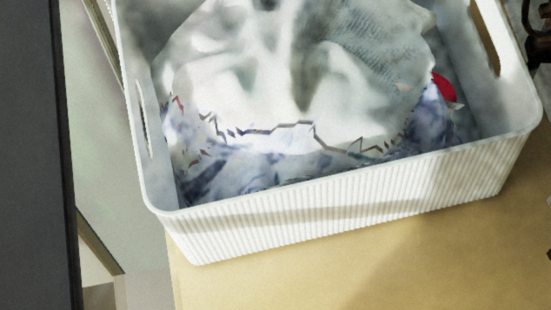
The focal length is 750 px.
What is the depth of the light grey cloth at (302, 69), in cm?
80.9
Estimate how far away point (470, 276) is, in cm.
80.4
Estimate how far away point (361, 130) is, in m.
0.727
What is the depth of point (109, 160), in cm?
120.2
